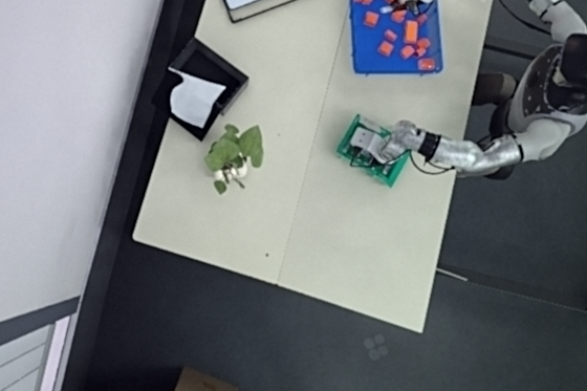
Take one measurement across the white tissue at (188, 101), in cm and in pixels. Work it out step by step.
True size ≈ 12.1 cm
Edge pixels: (183, 119), (196, 78)
Size in the image = sqrt((196 - 183)^2 + (119 - 78)^2) = 43 px
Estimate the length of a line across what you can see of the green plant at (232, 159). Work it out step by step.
True size ≈ 18.3 cm
Edge pixels: (214, 186), (257, 124)
Size in the image = sqrt((257 - 214)^2 + (186 - 124)^2) = 75 px
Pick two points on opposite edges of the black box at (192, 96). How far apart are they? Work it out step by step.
True size ≈ 22.8 cm
Edge pixels: (174, 120), (223, 57)
Size in the image = sqrt((223 - 174)^2 + (120 - 57)^2) = 80 px
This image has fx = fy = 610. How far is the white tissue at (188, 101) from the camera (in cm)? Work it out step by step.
Depth = focal length * true size / size in the image = 610 * 12.1 / 43 = 171.7 cm
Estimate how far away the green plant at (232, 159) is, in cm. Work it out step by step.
Depth = focal length * true size / size in the image = 610 * 18.3 / 75 = 148.8 cm
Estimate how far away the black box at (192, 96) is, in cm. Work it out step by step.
Depth = focal length * true size / size in the image = 610 * 22.8 / 80 = 173.8 cm
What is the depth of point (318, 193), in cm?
170.0
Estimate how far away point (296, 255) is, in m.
1.666
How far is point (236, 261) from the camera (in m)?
1.666
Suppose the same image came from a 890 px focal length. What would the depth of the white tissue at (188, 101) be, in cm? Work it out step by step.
Depth = focal length * true size / size in the image = 890 * 12.1 / 43 = 250.4 cm
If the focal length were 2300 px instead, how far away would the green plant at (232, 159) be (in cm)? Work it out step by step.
Depth = focal length * true size / size in the image = 2300 * 18.3 / 75 = 561.2 cm
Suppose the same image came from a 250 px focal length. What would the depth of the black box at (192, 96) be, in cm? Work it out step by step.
Depth = focal length * true size / size in the image = 250 * 22.8 / 80 = 71.2 cm
